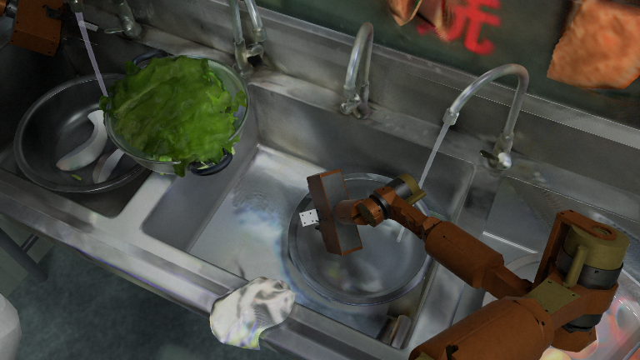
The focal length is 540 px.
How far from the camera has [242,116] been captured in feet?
3.602

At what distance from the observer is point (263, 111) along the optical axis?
1.235 meters

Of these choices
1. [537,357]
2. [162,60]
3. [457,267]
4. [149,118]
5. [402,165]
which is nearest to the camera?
[537,357]

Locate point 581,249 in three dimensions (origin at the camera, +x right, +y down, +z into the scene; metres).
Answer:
(0.271, 0.072, 0.556)

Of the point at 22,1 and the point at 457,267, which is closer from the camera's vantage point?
the point at 457,267

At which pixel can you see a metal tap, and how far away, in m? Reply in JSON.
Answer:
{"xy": [361, 42], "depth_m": 0.861}

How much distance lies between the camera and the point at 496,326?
46.4 centimetres

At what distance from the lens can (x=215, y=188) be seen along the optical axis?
1226 mm

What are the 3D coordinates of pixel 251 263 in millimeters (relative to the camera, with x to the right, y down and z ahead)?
(-152, 185, 1189)

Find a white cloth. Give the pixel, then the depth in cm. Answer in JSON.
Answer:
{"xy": [241, 317], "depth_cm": 84.3}

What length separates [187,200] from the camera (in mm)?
1113

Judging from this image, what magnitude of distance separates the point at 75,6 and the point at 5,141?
0.518 metres

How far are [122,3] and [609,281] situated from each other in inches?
42.48

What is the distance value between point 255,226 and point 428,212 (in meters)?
0.393

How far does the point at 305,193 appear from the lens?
4.218 feet

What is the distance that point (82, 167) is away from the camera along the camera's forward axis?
4.275 ft

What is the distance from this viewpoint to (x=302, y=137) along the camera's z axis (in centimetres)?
124.7

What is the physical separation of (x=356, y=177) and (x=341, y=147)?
7.6cm

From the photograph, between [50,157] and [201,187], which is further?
[50,157]
